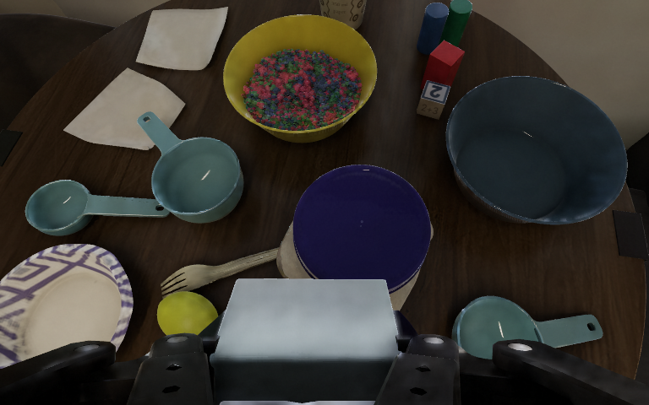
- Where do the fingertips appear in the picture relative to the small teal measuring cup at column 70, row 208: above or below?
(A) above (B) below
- (B)
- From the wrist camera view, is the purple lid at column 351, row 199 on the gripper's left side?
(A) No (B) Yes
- (A)
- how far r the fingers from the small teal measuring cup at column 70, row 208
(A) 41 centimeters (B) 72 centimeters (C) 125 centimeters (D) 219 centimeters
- (A)
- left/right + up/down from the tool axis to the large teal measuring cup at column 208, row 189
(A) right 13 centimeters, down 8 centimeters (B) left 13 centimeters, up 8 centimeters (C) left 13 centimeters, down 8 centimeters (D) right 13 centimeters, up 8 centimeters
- (B)
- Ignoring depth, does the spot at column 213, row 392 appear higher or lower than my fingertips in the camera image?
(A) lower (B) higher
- (A)
